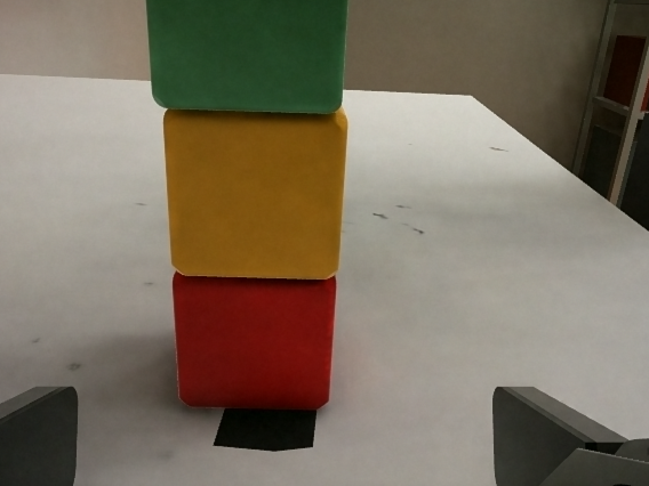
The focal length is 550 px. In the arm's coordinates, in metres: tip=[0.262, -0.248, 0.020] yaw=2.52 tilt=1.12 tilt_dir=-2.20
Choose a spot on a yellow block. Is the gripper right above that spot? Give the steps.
Yellow block: at (239, 202)
Where the gripper would land: below the picture
Offset right in the picture ≈ -0.015 m
Offset up in the picture ≈ 0.046 m
Picture right, in the arm's axes = (cos(yaw), sin(yaw)) = (cos(2.52), sin(2.52)) = (-0.813, 0.582)
Picture up, in the arm's axes = (-sin(yaw), cos(yaw)) = (-0.582, -0.813)
Move = offset right × picture right + offset up × picture up = -0.015 × (-0.813, 0.582) + 0.046 × (-0.582, -0.813) = (-0.015, -0.046) m
Target = tip + move = (0.262, -0.248) + (-0.015, -0.046) = (0.247, -0.294) m
Distance to move = √((-0.015)² + (-0.046)²) = 0.048 m
Lined up (within 0.02 m)? 0.048 ≥ 0.02, so no
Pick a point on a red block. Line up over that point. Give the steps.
Red block: at (259, 365)
Where the gripper would land: below the picture
Offset right in the picture ≈ -0.010 m
Offset up in the picture ≈ 0.047 m
Picture right, in the arm's axes = (cos(yaw), sin(yaw)) = (cos(2.52), sin(2.52)) = (-0.813, 0.582)
Picture up, in the arm's axes = (-sin(yaw), cos(yaw)) = (-0.582, -0.813)
Move = offset right × picture right + offset up × picture up = -0.010 × (-0.813, 0.582) + 0.047 × (-0.582, -0.813) = (-0.019, -0.044) m
Target = tip + move = (0.262, -0.248) + (-0.019, -0.044) = (0.243, -0.292) m
Distance to move = √((-0.019)² + (-0.044)²) = 0.048 m
Lined up already (within 0.02 m)? 0.048 ≥ 0.02, so no
